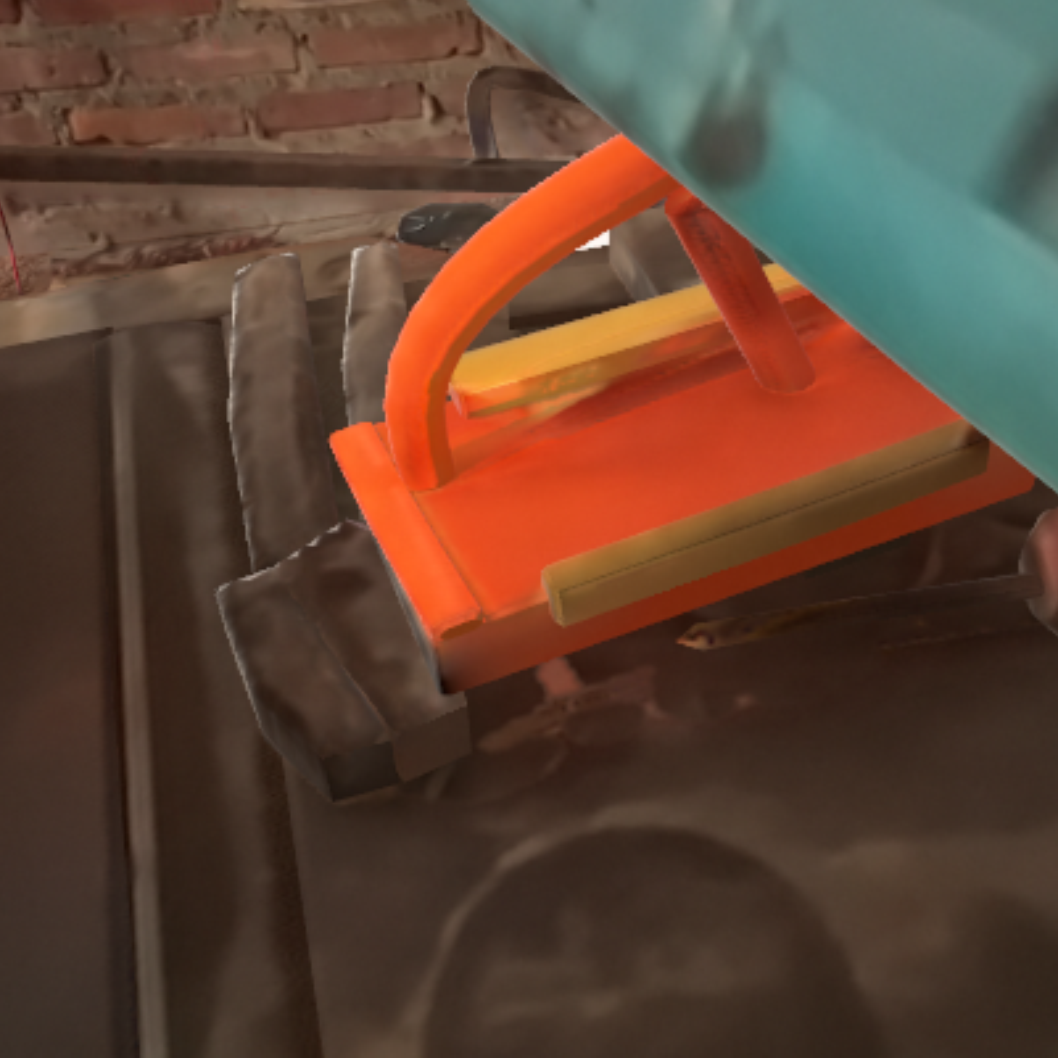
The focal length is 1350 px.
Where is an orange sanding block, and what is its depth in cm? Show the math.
Location: (523, 460)
Edge pixels: (576, 161), (730, 595)
Span in pixels = √((730 - 576)² + (595 - 161)²) = 461 px
Physical span ≈ 9.7 cm
Distance from the camera = focal length · physical span / span in pixels = 1350 · 9.7 / 461 = 28.4 cm
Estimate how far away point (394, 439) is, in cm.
29.1
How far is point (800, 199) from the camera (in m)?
0.146
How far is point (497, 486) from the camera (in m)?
0.295
